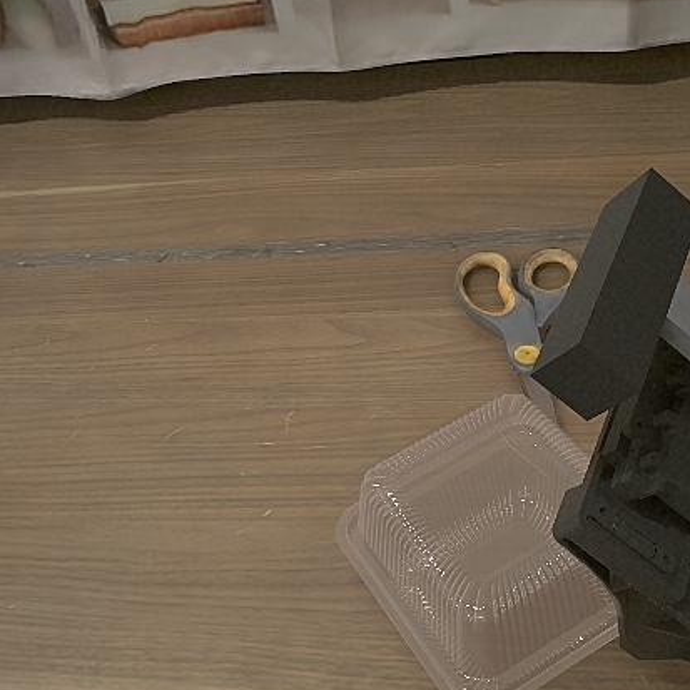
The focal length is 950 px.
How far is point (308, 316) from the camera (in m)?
0.653
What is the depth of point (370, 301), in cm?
65.3
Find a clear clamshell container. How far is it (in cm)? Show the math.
Pixel: (450, 568)
Edge pixels: (419, 436), (574, 664)
Apparent span = √((574 - 419)² + (664 - 436)²) = 276 px
Physical span ≈ 12.2 cm
Depth = focal length × physical span / apparent span = 950 × 12.2 / 276 = 42.0 cm
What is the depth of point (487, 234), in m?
0.684
